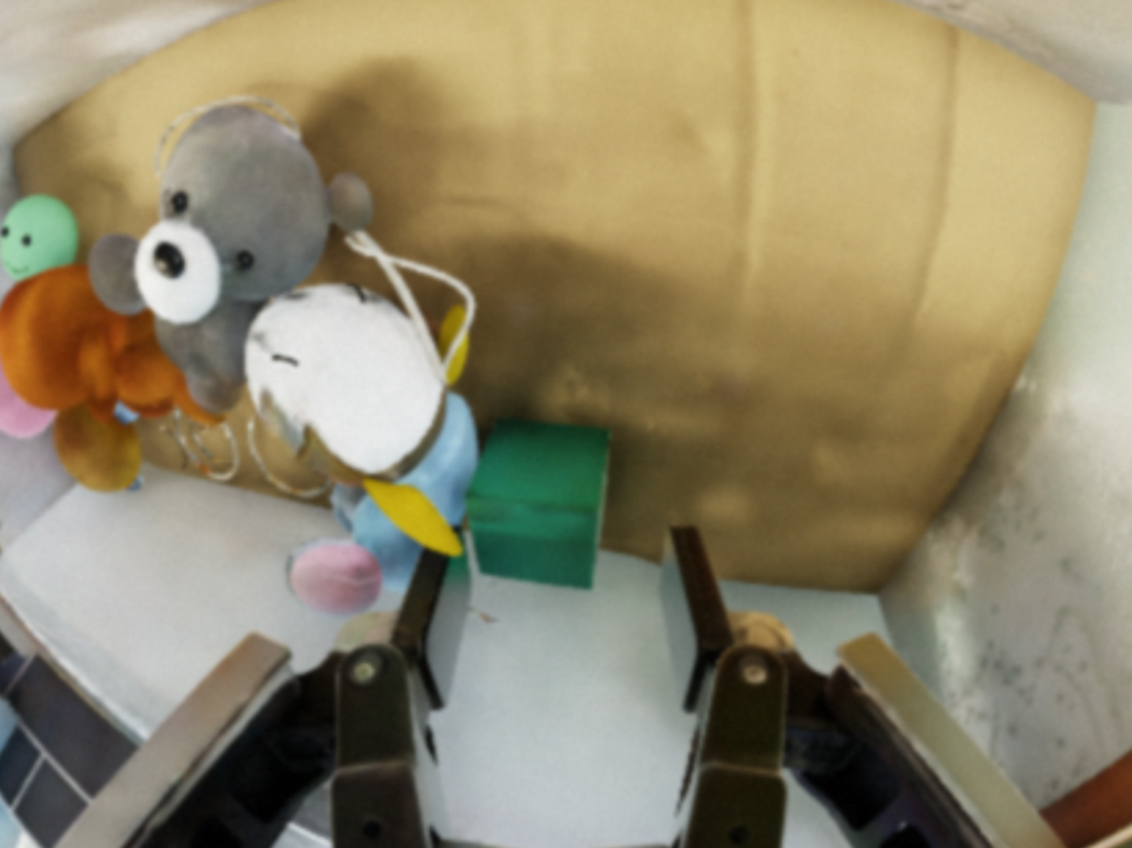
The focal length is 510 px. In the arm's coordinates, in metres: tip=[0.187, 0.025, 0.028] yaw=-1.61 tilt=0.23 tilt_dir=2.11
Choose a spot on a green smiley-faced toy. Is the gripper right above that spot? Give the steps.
Green smiley-faced toy: at (50, 232)
Going straight down, the gripper lands at: (583, 480)
Error right in the picture ≈ -0.150 m
Error up in the picture ≈ 0.091 m
Picture right, in the arm's axes = (cos(yaw), sin(yaw)) = (cos(-1.61), sin(-1.61)) = (-0.039, -0.999)
Picture up, in the arm's axes = (-sin(yaw), cos(yaw)) = (0.999, -0.039)
Move = error right · picture right + error up · picture up = -0.150 · (-0.039, -0.999) + 0.091 · (0.999, -0.039) = (0.097, 0.146) m
New position = tip + move = (0.187, 0.025) + (0.097, 0.146) = (0.284, 0.171) m
Length of the move = √(0.097² + 0.146²) = 0.175 m
Lined up (within 0.02 m)? 0.175 ≥ 0.02, so no
